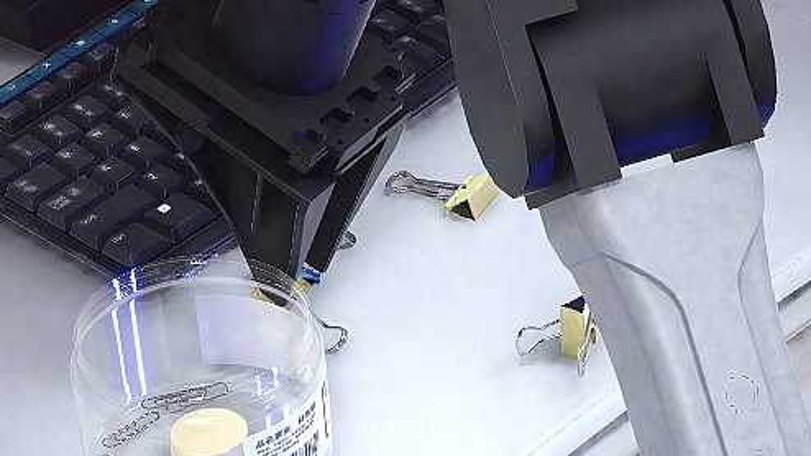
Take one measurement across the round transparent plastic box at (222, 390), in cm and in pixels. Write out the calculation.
Actual size: about 10.0 cm
Edges: (75, 412), (326, 376)
Size in the image = sqrt((326 - 75)^2 + (412 - 376)^2) = 254 px
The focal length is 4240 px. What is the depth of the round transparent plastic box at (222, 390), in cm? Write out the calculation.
Distance from the camera = focal length * actual size / size in the image = 4240 * 10.0 / 254 = 166.9 cm
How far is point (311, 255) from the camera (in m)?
1.771
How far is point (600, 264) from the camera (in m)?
1.380
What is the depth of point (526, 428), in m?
1.723
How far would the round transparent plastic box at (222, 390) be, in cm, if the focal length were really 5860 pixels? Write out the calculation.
Distance from the camera = focal length * actual size / size in the image = 5860 * 10.0 / 254 = 230.7 cm
